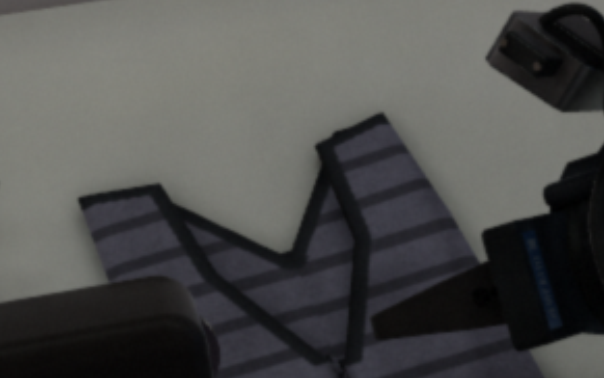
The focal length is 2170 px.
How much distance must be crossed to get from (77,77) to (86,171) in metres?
0.068

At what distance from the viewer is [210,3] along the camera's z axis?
1.165 m

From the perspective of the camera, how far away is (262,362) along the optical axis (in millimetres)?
983

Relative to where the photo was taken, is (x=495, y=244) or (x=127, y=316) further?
(x=495, y=244)

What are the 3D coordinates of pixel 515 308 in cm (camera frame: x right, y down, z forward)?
(8.1, 4.5, 82.4)

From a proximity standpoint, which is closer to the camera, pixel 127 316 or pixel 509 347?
pixel 127 316

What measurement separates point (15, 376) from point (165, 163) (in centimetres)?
77.1

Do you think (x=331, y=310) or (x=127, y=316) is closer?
(x=127, y=316)

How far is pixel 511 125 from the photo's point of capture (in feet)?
3.580

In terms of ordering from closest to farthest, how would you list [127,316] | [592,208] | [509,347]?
[127,316], [592,208], [509,347]

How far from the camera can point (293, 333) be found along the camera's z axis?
0.993m

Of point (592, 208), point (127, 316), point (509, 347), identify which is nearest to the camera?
point (127, 316)

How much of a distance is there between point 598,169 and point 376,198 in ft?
0.726

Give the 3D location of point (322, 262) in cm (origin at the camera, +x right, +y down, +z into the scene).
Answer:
(1.0, 3.5, 102.8)

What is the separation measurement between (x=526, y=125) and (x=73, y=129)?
0.229m

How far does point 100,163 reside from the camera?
3.569 feet

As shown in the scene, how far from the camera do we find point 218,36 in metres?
1.147

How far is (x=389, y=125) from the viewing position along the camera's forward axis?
1.085 metres

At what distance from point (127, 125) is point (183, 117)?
0.094 feet

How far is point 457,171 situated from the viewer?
3.516 feet

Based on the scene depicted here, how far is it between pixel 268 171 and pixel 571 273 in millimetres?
272

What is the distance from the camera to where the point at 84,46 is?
1.147 meters

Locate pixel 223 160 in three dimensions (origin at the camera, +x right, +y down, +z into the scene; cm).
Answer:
(-3.9, -1.4, 108.4)
